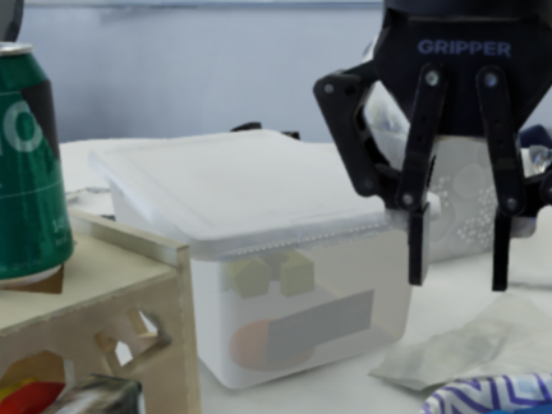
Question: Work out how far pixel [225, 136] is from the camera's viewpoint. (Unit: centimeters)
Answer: ~80.6 cm

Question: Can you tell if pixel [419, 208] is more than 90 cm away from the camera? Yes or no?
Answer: no

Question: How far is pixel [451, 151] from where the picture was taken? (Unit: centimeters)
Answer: ~74.7 cm

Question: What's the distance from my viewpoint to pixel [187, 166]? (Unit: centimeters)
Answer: ~69.0 cm

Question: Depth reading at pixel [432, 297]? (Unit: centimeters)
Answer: ~69.6 cm

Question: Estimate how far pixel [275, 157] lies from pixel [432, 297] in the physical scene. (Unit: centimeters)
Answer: ~19.4 cm

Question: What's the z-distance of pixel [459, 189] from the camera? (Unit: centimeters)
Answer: ~76.3 cm

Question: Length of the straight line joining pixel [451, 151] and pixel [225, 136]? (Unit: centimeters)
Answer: ~23.3 cm

